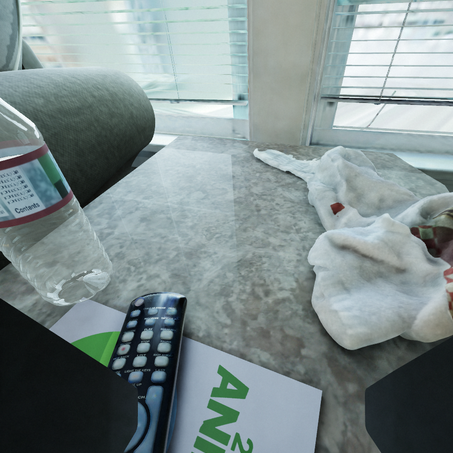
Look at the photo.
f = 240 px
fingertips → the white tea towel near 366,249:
8.0 inches.
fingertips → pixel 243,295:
6.5 inches.
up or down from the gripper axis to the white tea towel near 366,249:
Up.
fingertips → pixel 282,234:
9.6 inches.
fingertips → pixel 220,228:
10.0 inches.
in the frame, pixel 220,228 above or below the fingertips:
Above.
